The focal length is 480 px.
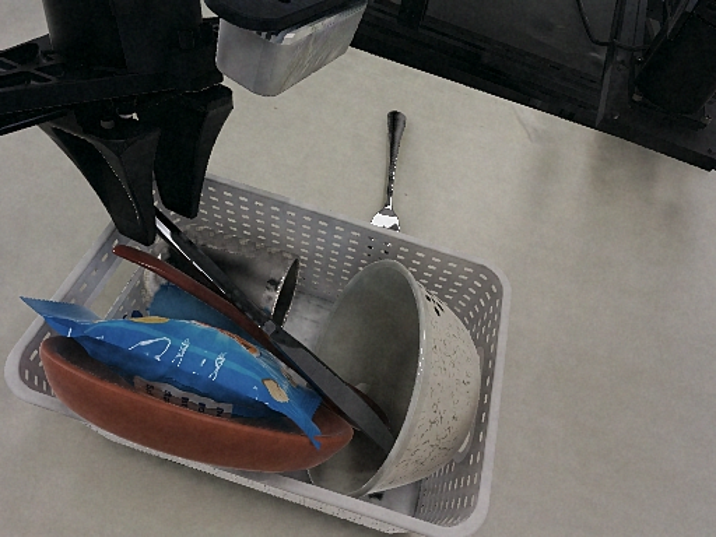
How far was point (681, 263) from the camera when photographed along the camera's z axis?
1.377ft

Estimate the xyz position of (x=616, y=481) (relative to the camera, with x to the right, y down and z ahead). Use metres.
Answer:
(0.166, 0.137, 0.306)

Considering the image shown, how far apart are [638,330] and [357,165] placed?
26.8 centimetres

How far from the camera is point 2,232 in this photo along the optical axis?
341 millimetres

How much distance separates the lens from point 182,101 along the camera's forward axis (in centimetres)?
22.3

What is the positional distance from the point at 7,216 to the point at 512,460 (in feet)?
1.29

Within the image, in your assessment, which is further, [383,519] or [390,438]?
[390,438]

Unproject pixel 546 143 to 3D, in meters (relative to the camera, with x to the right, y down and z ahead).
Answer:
(0.191, -0.127, 0.484)

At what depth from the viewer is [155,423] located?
16.3 centimetres

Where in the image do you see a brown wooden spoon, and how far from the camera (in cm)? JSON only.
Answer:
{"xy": [137, 259], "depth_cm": 23.8}

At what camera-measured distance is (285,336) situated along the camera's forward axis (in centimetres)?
26.6

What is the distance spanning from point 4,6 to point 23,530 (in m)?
0.50

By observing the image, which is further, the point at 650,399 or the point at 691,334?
the point at 691,334

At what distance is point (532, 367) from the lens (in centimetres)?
34.3

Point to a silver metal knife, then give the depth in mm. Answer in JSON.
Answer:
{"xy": [383, 438], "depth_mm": 267}

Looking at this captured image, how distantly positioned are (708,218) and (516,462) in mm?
329

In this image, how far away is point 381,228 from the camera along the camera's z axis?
275 millimetres

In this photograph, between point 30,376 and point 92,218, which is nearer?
point 30,376

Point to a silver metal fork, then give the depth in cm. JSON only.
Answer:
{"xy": [395, 120], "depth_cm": 46.3}

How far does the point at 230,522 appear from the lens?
263 millimetres
